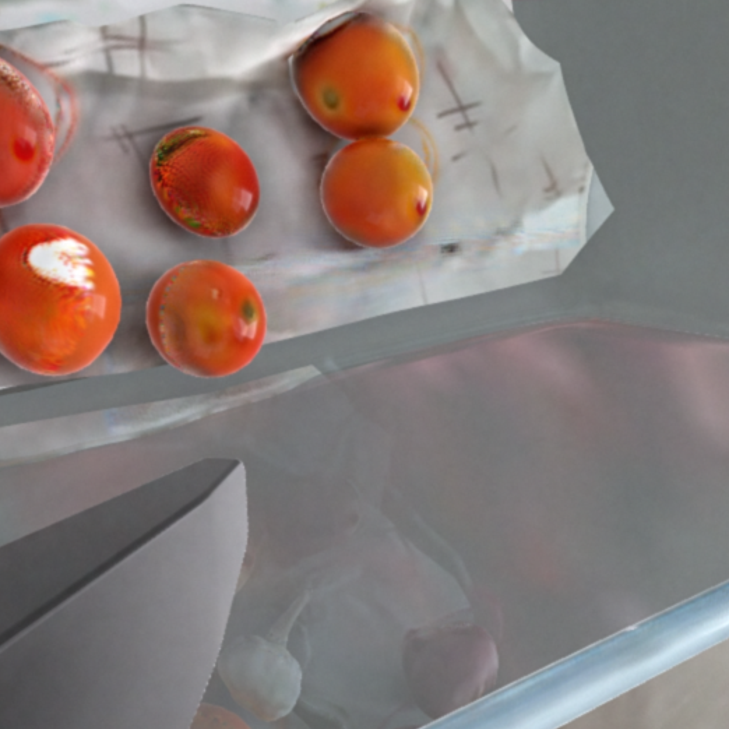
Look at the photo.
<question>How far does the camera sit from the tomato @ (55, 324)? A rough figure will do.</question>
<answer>35 cm from the camera.</answer>
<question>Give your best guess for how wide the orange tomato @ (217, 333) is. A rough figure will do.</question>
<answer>Something like 5 cm.</answer>
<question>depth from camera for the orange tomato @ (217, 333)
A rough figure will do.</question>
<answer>Roughly 38 cm.</answer>
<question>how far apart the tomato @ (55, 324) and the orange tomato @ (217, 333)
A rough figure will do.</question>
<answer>Around 6 cm.</answer>
